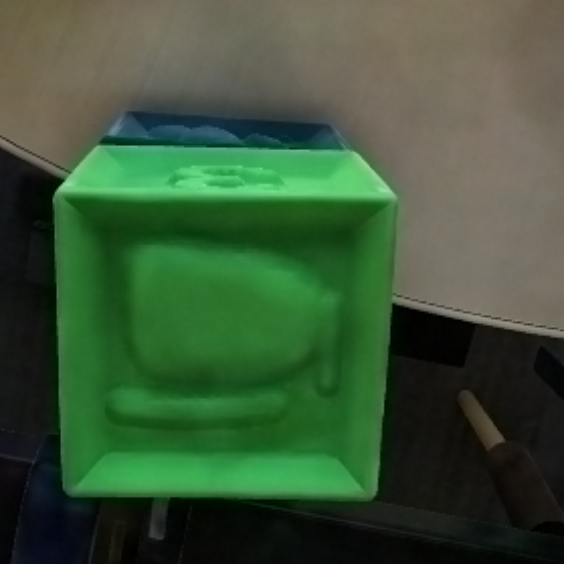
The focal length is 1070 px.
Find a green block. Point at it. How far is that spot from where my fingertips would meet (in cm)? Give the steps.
Where the fingertips would meet: pixel (299, 482), depth ≈ 13.6 cm
Green block: pixel (235, 348), depth ≈ 17.6 cm
Forward = object depth - fingertip depth = 17.6 - 13.6 = 4.0 cm
Right of the fingertips ≈ -0.8 cm
Down from the fingertips ≈ -2.0 cm
Straight-line distance = √(forward² + right² + down²) = √(4.0² + (-0.8)² + (-2.0)²) = 4.5 cm
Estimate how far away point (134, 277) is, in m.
0.173
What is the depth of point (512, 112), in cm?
27.0
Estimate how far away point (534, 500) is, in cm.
50.0
